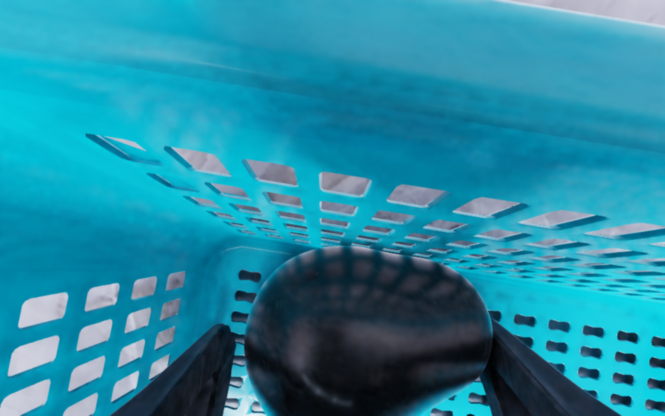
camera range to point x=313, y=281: 7 centimetres
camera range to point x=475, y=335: 8 centimetres
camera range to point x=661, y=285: 8 centimetres
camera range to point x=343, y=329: 7 centimetres
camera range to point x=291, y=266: 8 centimetres
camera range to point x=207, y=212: 8 centimetres
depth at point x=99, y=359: 13 centimetres
